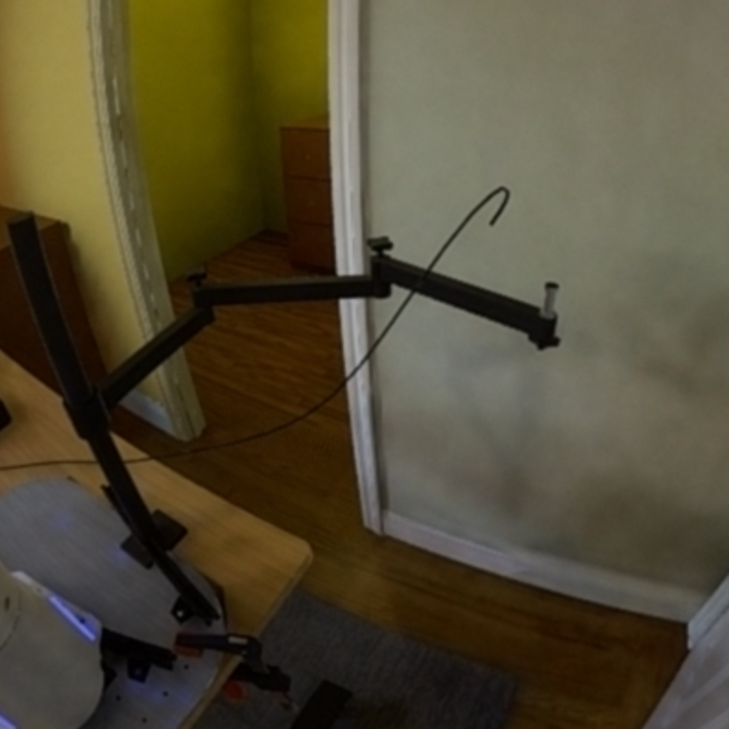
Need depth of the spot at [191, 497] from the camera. 679 mm
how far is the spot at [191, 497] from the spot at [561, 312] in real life 658 mm
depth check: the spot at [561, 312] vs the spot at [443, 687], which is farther the spot at [443, 687]
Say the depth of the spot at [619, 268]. 734 mm
